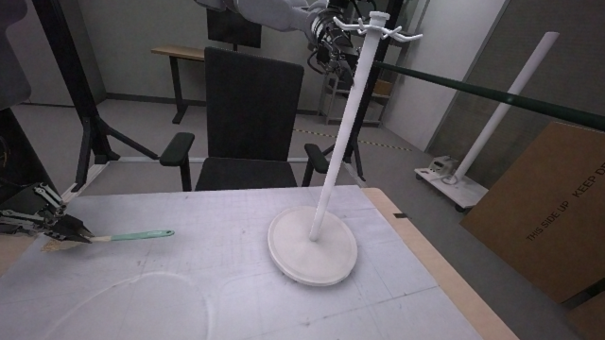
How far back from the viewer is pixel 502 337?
407mm

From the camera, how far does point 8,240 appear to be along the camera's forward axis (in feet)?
1.323

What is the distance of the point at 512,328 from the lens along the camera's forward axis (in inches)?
40.97

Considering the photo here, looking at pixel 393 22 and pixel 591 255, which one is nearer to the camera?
pixel 591 255

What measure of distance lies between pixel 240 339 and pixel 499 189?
1840 mm

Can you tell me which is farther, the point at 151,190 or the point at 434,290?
the point at 151,190

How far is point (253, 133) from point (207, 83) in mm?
314

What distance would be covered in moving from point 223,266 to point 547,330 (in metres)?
1.683

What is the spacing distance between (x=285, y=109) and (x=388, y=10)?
1.263 m

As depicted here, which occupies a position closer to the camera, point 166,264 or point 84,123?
point 166,264

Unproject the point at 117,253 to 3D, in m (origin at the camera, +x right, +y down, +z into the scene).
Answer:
(-0.355, 0.161, 0.397)

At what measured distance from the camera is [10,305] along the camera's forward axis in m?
0.307

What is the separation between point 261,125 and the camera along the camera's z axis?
1.100m

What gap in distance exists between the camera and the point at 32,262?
36.0 centimetres

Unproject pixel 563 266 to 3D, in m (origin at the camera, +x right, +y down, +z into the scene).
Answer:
(1.481, 0.549, 1.173)

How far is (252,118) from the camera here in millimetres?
1071

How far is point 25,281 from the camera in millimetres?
334
